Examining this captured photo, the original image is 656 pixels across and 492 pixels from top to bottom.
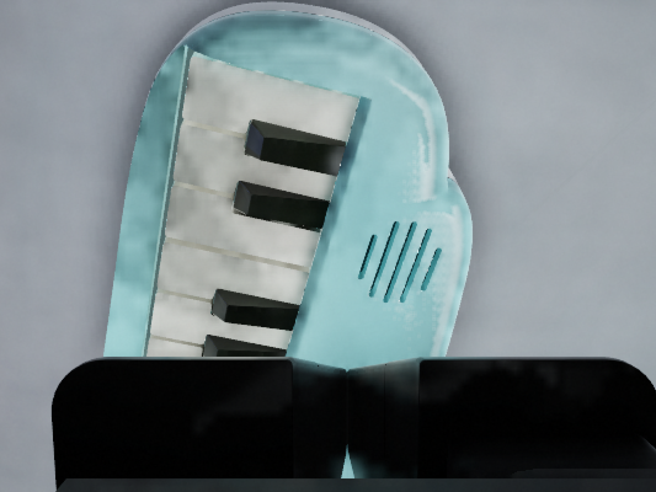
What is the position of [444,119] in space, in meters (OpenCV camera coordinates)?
(0.025, -0.027, 0.139)

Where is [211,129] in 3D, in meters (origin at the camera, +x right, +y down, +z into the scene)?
(-0.025, -0.025, 0.138)

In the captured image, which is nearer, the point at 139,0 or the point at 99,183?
the point at 139,0

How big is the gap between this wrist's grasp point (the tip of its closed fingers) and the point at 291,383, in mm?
75

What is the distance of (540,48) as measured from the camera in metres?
0.153

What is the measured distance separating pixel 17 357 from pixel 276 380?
15.0 centimetres

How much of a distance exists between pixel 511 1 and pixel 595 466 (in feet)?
0.369

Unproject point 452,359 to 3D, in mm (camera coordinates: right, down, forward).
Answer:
(15, 13, 76)

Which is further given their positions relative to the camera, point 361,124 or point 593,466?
point 361,124

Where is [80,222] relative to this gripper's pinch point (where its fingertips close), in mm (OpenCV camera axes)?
(-71, -39, 25)

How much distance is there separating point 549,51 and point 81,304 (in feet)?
0.470

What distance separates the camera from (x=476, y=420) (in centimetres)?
7.7

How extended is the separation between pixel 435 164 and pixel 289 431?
8.0 cm

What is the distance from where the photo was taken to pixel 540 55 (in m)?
0.154

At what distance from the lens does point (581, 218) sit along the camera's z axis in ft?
0.581

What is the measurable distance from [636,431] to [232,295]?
0.103 metres

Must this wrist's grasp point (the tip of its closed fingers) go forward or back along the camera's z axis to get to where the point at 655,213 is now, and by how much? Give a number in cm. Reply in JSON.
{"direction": "forward", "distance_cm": 2.8}

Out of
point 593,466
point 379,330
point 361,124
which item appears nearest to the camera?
point 593,466

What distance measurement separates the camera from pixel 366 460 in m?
0.114

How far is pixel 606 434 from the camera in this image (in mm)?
76

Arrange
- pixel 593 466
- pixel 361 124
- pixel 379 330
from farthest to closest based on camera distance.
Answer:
pixel 379 330 → pixel 361 124 → pixel 593 466

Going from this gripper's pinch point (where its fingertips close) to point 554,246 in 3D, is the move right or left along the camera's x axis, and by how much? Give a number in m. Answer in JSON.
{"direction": "right", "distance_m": 0.059}

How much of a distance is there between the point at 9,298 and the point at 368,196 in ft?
0.367

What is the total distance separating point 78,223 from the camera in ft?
0.570

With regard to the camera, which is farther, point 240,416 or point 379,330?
point 379,330

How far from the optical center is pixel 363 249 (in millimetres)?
150

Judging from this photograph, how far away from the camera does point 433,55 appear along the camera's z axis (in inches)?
6.03
